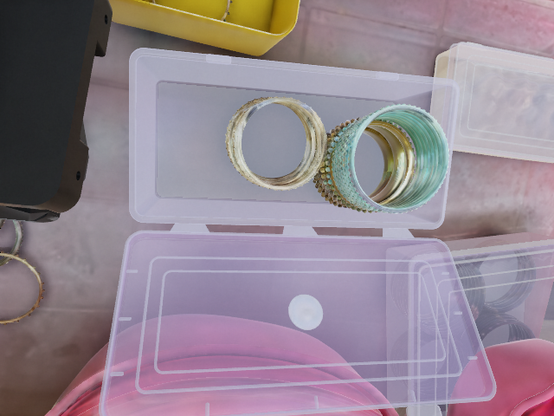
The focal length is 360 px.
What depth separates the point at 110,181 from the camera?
272 millimetres

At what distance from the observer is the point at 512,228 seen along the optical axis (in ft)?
1.117

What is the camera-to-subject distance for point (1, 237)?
261 millimetres

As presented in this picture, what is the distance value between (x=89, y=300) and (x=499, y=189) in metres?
0.361

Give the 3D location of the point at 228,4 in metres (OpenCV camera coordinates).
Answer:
(-0.034, -0.146, 0.262)

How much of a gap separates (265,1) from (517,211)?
28.8 cm

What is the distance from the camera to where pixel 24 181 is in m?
0.084

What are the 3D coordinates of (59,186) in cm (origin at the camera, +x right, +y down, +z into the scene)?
(-5.1, -0.5, 8.5)

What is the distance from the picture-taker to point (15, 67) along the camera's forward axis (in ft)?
0.287

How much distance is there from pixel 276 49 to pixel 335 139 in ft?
0.289

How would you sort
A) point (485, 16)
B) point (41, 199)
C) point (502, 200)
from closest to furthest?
point (41, 199) < point (485, 16) < point (502, 200)

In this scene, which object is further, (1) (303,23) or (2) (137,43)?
(1) (303,23)

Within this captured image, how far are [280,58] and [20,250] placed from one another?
24.1cm

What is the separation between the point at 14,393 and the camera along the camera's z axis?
0.916 feet

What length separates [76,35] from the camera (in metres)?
0.091

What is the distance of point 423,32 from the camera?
0.298 m

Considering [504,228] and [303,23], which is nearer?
[303,23]
